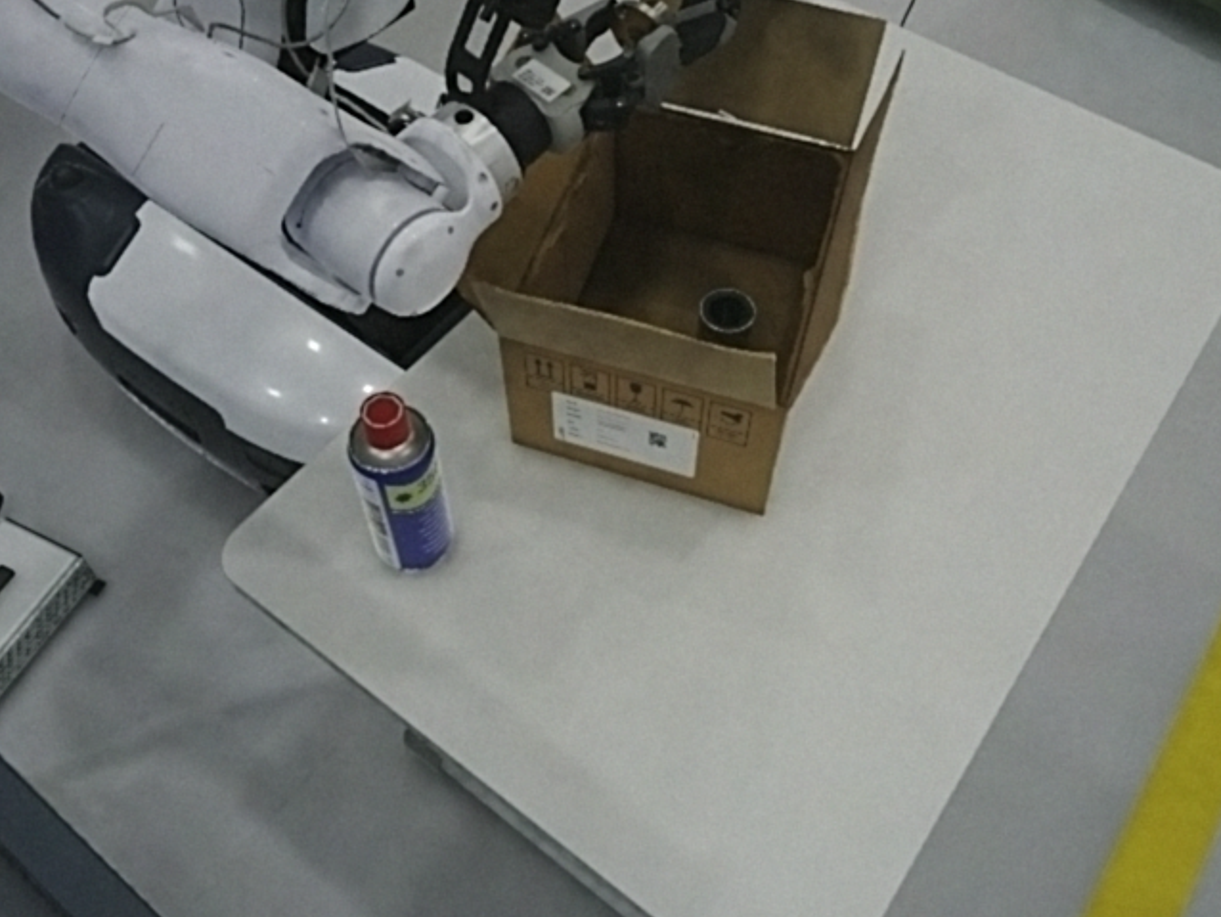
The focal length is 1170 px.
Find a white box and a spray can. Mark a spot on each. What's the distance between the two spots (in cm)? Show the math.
White box: pixel (6, 617), depth ≈ 148.0 cm
Spray can: pixel (412, 469), depth ≈ 86.6 cm
Gap across the image ≈ 67.3 cm
Depth gap = 148.0 - 86.6 = 61.4 cm
Total distance = √(gap across the image² + depth gap²) = √(67.3² + 61.4²) = 91.1 cm
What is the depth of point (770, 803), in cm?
88.2
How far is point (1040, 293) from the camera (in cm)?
119.3
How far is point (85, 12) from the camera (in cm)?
64.1
